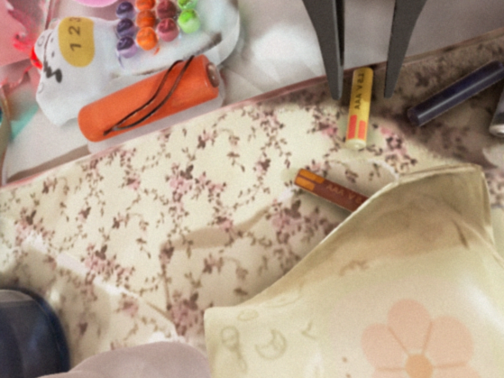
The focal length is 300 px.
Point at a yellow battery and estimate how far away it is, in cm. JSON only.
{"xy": [360, 106], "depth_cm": 15.5}
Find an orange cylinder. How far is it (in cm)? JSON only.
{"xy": [187, 87], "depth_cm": 19.5}
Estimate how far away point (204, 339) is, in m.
0.16
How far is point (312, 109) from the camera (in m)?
0.17
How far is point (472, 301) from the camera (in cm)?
8.6
